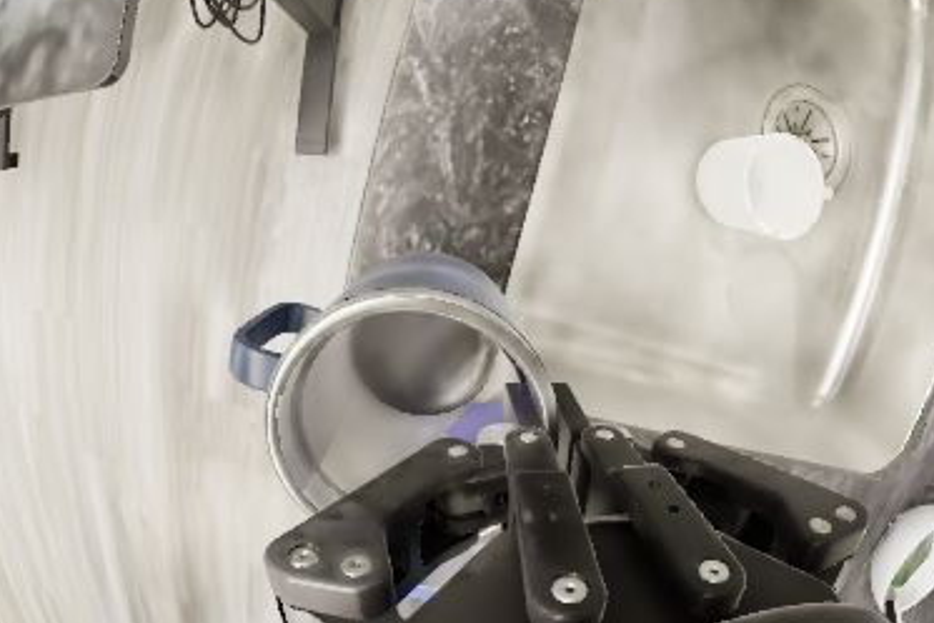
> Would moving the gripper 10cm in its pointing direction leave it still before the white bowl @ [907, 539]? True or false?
false
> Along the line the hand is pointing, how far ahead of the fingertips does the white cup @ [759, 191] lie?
For the fingertips to be even with the white cup @ [759, 191], the arm must advance 24cm.
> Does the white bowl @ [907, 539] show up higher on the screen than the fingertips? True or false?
False.
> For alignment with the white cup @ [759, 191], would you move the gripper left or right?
Relative to my fingers, the white cup @ [759, 191] is on my right.
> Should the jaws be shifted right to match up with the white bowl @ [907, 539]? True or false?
true
